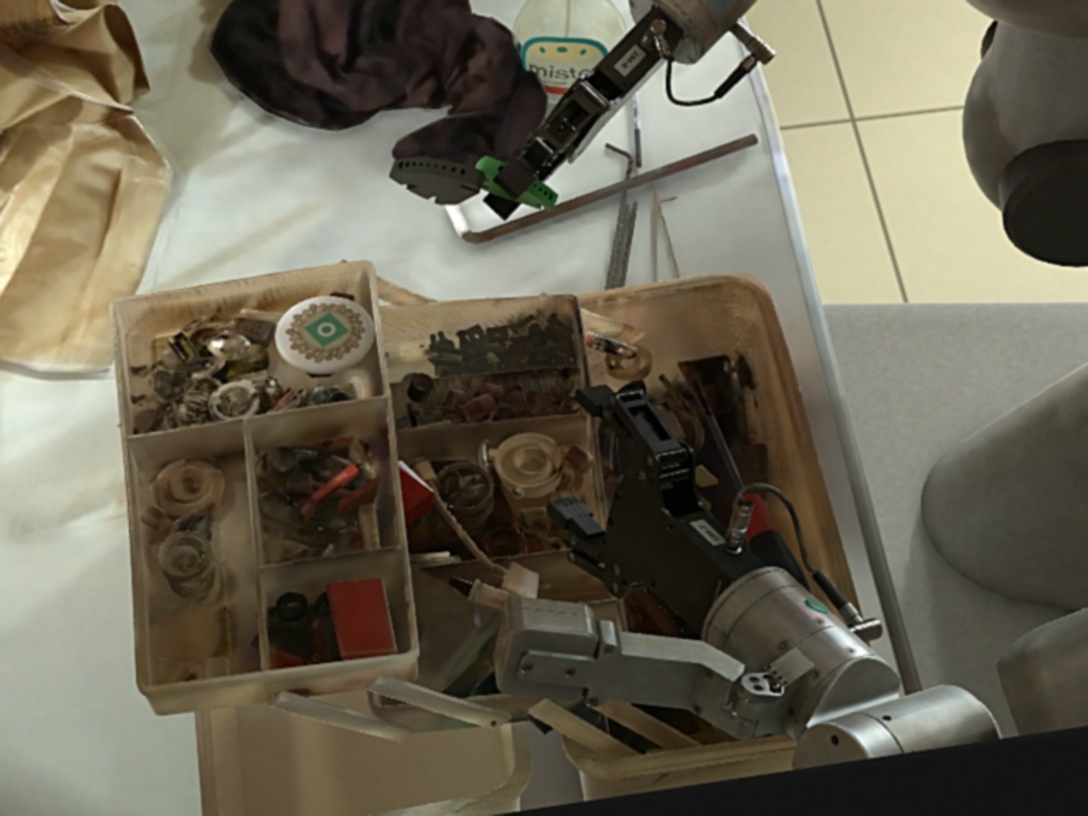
the white round badge at x=336, y=322, width
(Unit: cm) A rough figure will do.
6 cm
Looking at this photo, is the large brown hex key at x=720, y=150 or the white round badge at x=336, y=322 farther from where the picture was taken?
The large brown hex key
